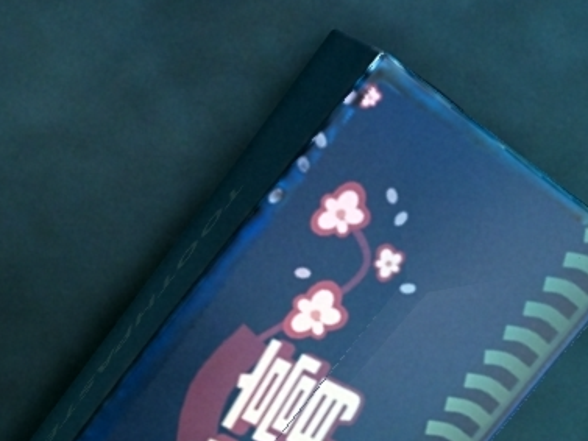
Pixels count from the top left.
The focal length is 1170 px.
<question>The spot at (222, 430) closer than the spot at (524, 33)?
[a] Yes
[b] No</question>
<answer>[a]</answer>
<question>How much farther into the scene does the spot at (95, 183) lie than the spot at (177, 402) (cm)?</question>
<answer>2.8 cm</answer>
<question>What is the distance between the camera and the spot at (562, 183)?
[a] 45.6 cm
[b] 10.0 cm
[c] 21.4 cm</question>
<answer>[c]</answer>
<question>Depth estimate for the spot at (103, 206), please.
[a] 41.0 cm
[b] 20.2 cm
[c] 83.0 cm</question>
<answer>[b]</answer>
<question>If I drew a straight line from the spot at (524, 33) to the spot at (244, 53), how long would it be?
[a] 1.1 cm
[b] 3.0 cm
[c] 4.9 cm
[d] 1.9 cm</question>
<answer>[c]</answer>
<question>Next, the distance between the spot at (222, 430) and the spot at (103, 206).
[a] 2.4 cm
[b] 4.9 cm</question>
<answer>[b]</answer>
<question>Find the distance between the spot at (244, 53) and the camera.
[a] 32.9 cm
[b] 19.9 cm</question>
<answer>[b]</answer>
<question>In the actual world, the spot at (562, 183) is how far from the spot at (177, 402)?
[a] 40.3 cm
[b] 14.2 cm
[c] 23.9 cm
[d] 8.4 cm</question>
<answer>[d]</answer>
